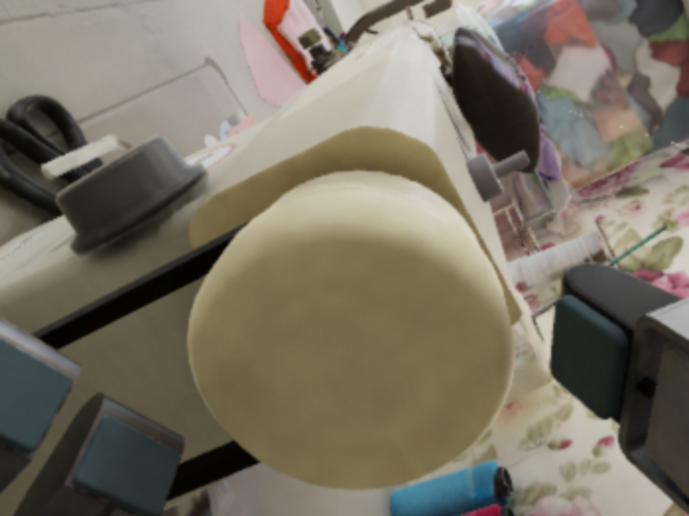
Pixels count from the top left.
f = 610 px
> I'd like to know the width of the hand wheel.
2.9 inches
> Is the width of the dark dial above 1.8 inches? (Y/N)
N
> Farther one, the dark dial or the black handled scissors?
The black handled scissors
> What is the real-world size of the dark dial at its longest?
1.6 inches
